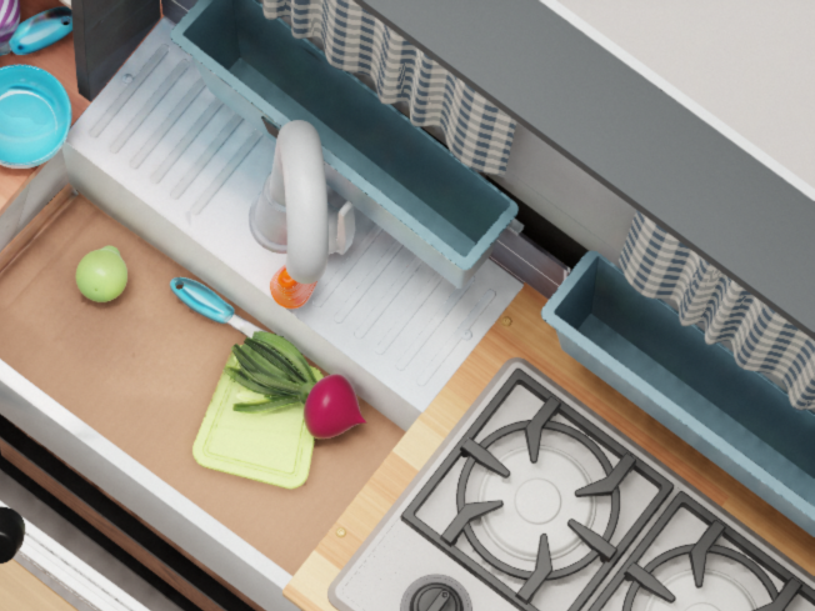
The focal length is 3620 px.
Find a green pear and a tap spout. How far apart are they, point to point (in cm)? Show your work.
Green pear: pixel (105, 273), depth ≈ 259.6 cm
Tap spout: pixel (304, 190), depth ≈ 230.6 cm
Gap in the image plane ≈ 15.2 cm
Depth gap = 259.6 - 230.6 = 29.0 cm
Straight-line distance = √(gap in the image plane² + depth gap²) = √(15.2² + 29.0²) = 32.7 cm
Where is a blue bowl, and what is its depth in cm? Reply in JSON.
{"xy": [35, 123], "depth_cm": 254.4}
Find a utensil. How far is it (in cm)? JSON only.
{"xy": [203, 299], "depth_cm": 260.7}
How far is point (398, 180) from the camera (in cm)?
248.0
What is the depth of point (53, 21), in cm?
254.9
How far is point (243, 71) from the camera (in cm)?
250.2
